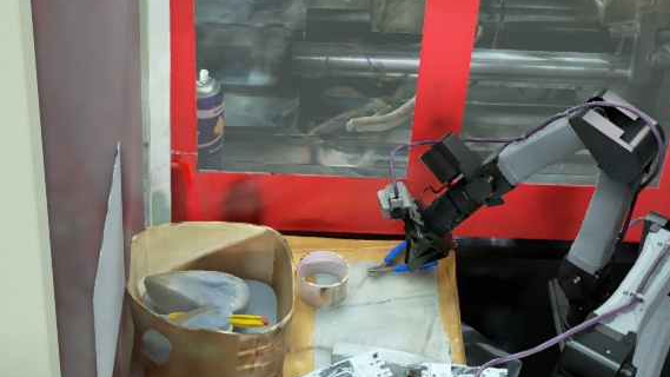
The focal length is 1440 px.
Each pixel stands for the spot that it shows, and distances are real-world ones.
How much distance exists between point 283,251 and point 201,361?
0.228 m

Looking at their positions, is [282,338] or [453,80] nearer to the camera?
[282,338]

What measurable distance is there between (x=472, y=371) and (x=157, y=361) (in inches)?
18.40

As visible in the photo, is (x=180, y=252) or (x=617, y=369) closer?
(x=617, y=369)

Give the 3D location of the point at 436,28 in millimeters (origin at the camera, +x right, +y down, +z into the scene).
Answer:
(159, -251, 2258)

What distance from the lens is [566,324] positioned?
2328 millimetres

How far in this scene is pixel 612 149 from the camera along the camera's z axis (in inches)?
81.50

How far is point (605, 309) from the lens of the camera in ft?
5.812

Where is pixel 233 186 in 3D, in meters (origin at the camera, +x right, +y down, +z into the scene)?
(-0.173, -0.003, 2.461)

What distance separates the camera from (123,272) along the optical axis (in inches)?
80.64

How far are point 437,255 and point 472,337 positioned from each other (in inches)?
25.10

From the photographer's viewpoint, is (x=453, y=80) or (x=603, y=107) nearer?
(x=603, y=107)

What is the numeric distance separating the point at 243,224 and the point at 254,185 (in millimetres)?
238

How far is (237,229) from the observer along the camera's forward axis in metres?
2.235

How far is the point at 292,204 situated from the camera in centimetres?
248.8

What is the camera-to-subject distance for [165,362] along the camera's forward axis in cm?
211.6

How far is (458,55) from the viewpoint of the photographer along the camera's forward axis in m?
2.292
